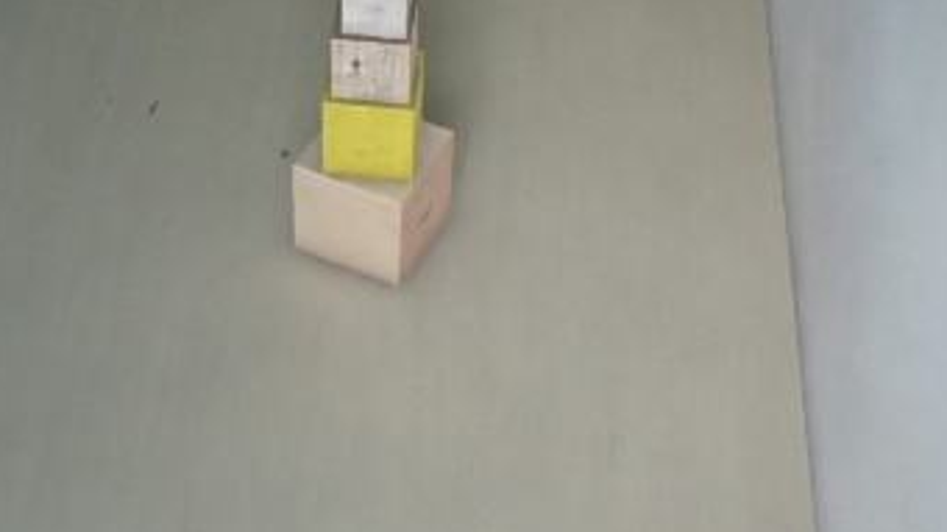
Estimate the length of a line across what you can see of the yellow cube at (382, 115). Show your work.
Actual span ≈ 6.3 cm
Opposite edges: (323, 115), (420, 115)
Span in pixels = 420 − 323 = 97 px
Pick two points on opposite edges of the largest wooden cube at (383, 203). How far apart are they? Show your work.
Actual span ≈ 11.2 cm
Opposite edges: (293, 203), (450, 203)
Span in pixels = 450 − 293 = 157 px
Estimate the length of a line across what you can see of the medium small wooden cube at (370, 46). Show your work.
Actual span ≈ 5.3 cm
Opposite edges: (331, 43), (417, 50)
Span in pixels = √((417 − 331)² + (50 − 43)²) = 86 px
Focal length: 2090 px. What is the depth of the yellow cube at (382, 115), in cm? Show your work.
Distance from the camera = focal length × actual span ÷ span in pixels = 2090 × 6.3 ÷ 97 = 135.7 cm
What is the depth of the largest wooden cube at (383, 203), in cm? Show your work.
Distance from the camera = focal length × actual span ÷ span in pixels = 2090 × 11.2 ÷ 157 = 149.1 cm
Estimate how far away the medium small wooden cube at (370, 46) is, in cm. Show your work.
Distance from the camera = focal length × actual span ÷ span in pixels = 2090 × 5.3 ÷ 86 = 128.8 cm
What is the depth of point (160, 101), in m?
1.521
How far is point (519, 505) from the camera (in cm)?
131.1
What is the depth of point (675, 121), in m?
1.579
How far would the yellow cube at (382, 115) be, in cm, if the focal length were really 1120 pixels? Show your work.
Distance from the camera = focal length × actual span ÷ span in pixels = 1120 × 6.3 ÷ 97 = 72.7 cm
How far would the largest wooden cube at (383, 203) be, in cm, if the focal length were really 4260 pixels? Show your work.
Distance from the camera = focal length × actual span ÷ span in pixels = 4260 × 11.2 ÷ 157 = 303.9 cm
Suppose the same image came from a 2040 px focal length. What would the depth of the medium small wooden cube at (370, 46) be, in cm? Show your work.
Distance from the camera = focal length × actual span ÷ span in pixels = 2040 × 5.3 ÷ 86 = 125.7 cm
